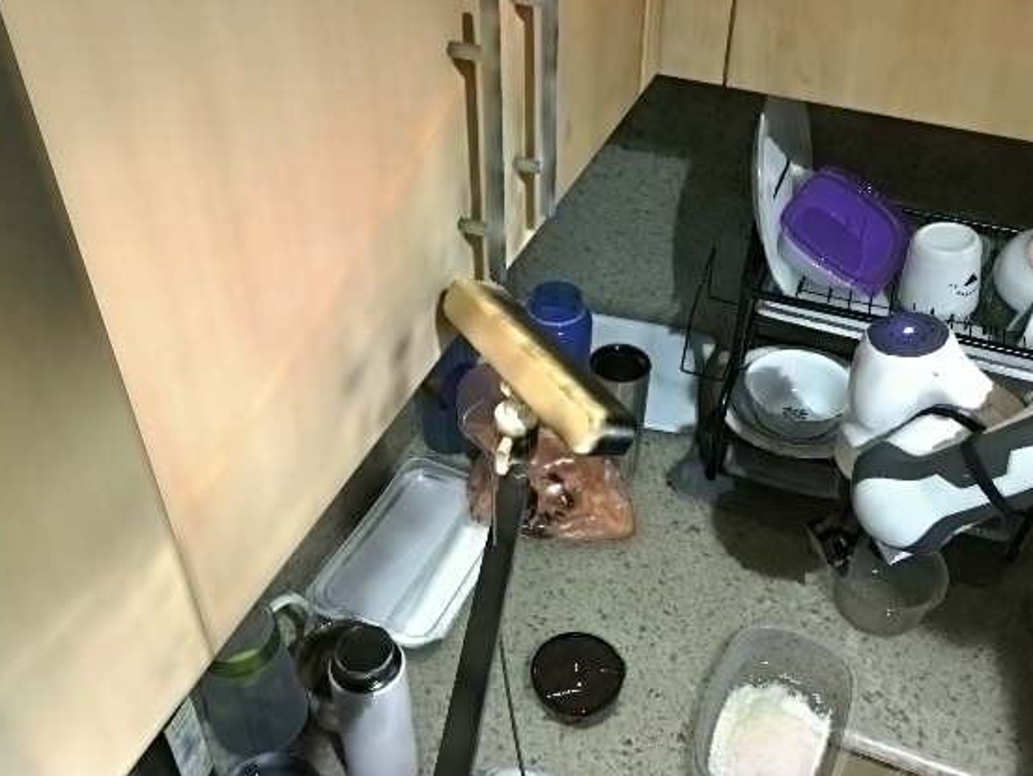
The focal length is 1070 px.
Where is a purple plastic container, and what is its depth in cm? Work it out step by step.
Position in the image: (862, 227)
Edge pixels: (799, 191), (898, 265)
Size in the image = sqrt((898 - 799)**2 + (265 - 191)**2) = 124 px
True size ~ 14.9 cm
Depth = focal length * true size / size in the image = 1070 * 14.9 / 124 = 128.6 cm
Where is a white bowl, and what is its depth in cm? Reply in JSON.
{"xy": [785, 406], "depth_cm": 148.8}
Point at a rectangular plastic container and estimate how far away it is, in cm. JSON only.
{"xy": [383, 569], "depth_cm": 135.1}
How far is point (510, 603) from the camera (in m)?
1.32
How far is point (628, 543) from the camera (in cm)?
140.0
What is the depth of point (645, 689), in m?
1.24
